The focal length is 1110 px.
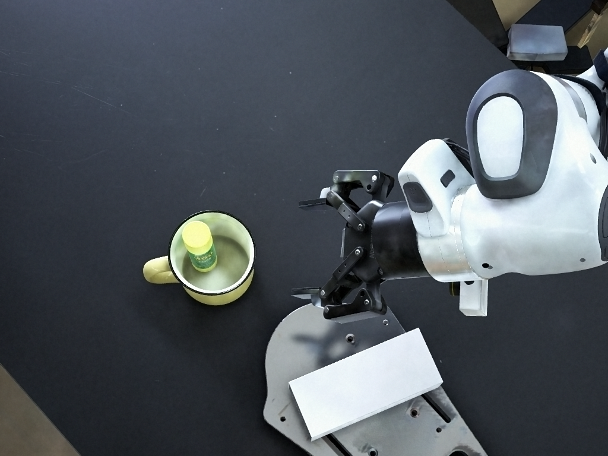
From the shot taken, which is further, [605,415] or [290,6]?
[290,6]

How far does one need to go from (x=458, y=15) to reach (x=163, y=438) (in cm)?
62.5

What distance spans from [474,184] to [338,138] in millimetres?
360

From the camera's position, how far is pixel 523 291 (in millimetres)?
1292

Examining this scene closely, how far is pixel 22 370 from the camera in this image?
125.8cm

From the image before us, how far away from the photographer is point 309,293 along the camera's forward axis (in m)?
1.11

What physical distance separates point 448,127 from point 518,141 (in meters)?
0.41

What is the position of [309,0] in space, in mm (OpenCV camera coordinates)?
(6, -283, 1386)

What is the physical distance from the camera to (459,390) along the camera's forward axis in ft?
4.13

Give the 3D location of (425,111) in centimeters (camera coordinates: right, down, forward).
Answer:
(14.7, -14.1, 134.9)

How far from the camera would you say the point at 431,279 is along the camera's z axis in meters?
1.29

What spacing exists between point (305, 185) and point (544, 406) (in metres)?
0.38

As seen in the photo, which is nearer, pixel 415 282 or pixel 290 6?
pixel 415 282

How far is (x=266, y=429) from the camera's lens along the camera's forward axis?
1245 millimetres

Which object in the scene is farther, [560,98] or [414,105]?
[414,105]

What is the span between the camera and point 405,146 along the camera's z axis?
1.34 metres

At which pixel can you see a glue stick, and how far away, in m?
[205,263], 1.247 m

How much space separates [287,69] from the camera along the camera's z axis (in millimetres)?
1362
